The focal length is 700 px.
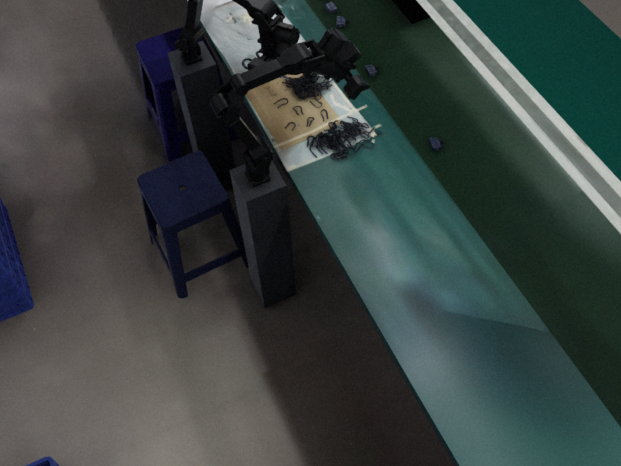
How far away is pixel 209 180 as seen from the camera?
8.561 ft

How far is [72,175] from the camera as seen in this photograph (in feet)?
10.564

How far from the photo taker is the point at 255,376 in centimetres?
268.0

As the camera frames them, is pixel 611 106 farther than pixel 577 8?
No

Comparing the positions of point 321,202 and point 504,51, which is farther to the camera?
point 504,51

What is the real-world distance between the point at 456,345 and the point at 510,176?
0.610 meters

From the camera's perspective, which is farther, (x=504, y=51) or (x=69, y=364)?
(x=69, y=364)

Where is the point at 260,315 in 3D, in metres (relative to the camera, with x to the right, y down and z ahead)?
(-0.198, 0.329, 2.816)

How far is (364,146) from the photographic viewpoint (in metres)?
2.306

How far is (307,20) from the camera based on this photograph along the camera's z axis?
2.638 m

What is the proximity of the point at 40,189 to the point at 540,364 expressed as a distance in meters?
2.315

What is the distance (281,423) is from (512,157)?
1.241m

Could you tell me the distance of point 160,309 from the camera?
9.319 feet

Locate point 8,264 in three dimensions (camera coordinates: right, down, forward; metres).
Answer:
(-1.156, 0.120, 2.651)

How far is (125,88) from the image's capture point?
3508 mm

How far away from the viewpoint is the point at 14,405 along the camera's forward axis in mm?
2638

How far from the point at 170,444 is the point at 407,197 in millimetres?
1243
